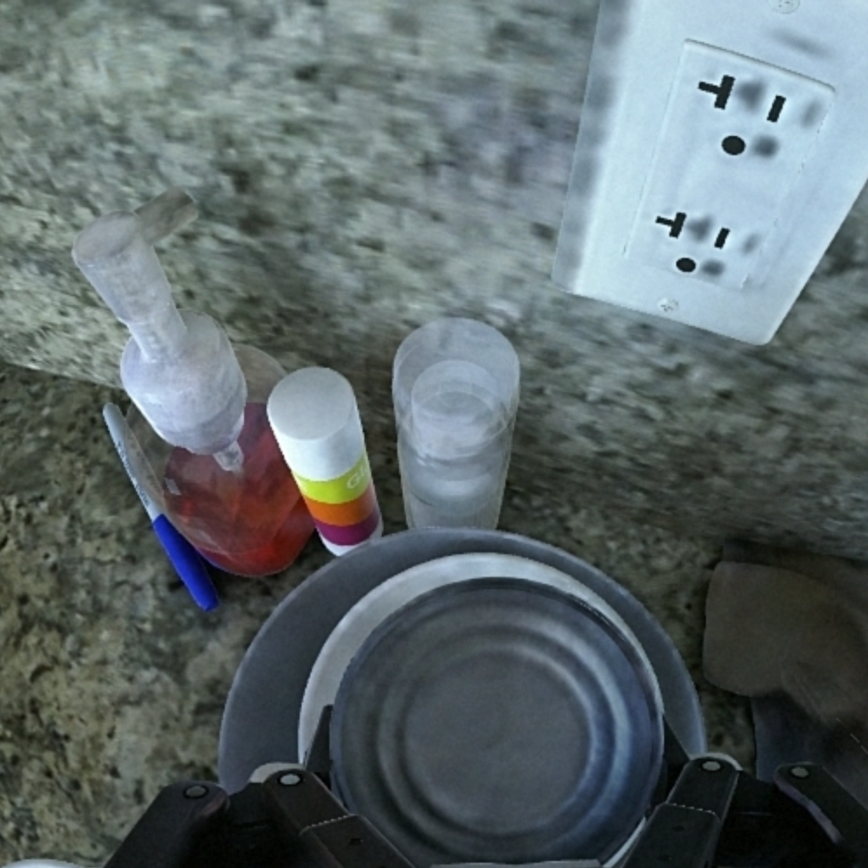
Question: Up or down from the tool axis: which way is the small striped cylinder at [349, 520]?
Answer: Up

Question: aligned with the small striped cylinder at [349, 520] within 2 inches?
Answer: No

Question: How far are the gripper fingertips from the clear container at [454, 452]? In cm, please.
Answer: 8.7 centimetres

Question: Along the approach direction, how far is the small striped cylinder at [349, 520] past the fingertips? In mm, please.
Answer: 102 millimetres

